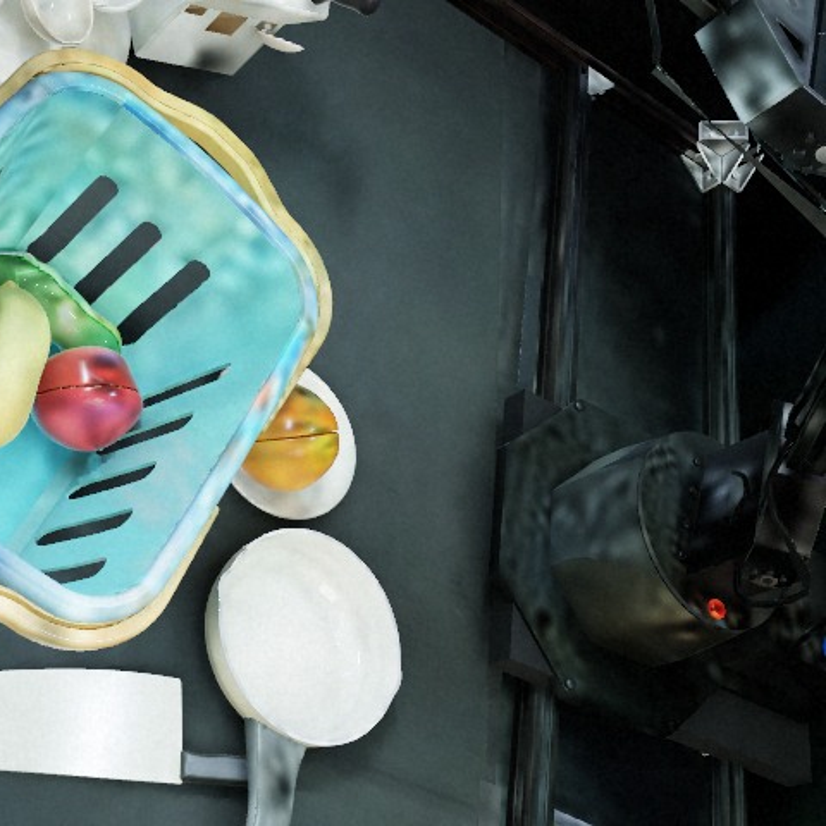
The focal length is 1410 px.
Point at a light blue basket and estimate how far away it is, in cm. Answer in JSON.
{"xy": [207, 210], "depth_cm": 69.5}
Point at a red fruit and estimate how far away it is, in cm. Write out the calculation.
Position in the image: (90, 410)
Opposite edges: (33, 418), (139, 418)
Size in the image = 139 - 33 = 106 px
True size ≈ 5.3 cm
Depth = focal length · true size / size in the image = 1410 · 5.3 / 106 = 70.5 cm
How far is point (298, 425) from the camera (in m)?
0.754
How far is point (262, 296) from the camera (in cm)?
70.7
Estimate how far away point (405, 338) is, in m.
0.913
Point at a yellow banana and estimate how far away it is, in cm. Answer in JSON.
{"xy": [16, 365], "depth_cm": 67.4}
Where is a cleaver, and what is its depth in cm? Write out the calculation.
Position in the image: (123, 732)
Opposite edges: (111, 779), (119, 671)
Size in the image = √((119 - 111)² + (779 - 671)²) = 108 px
True size ≈ 5.3 cm
Depth = focal length · true size / size in the image = 1410 · 5.3 / 108 = 69.2 cm
